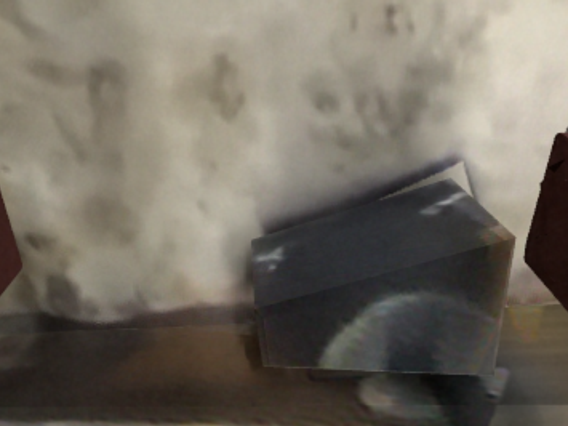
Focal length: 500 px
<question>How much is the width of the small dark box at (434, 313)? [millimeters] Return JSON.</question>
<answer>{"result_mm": 52}</answer>
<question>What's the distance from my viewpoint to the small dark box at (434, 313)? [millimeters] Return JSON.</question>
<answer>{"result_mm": 98}</answer>
